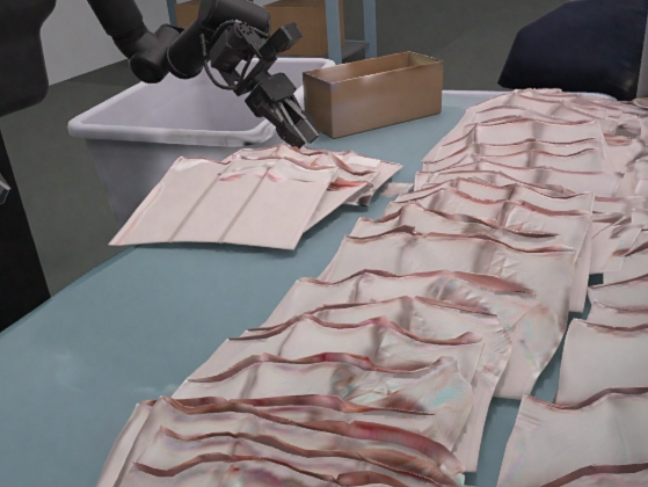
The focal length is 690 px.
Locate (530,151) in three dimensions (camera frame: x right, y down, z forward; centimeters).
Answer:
(32.3, -14.5, 108.8)

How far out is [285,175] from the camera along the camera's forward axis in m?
1.115

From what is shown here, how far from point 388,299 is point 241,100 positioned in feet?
5.758

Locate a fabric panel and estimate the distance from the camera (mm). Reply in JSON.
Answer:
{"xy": [224, 213], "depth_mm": 1058}

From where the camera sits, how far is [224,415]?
60.4cm

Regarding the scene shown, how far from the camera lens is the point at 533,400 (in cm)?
65.2

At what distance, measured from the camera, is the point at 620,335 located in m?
0.696

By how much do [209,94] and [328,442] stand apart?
78.65 inches

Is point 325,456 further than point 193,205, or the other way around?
point 193,205

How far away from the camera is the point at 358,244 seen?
88.4cm

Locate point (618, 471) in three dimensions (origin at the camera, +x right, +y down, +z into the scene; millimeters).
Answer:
(234, 181, 549)

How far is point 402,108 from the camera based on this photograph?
4.782 ft

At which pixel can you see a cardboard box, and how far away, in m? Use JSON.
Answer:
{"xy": [383, 88], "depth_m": 1.416}

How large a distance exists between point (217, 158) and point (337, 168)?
677mm

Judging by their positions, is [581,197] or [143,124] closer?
[581,197]

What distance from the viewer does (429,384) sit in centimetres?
63.0

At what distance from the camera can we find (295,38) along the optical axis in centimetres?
118.4

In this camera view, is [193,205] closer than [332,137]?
Yes

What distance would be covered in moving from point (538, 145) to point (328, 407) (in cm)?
68.8
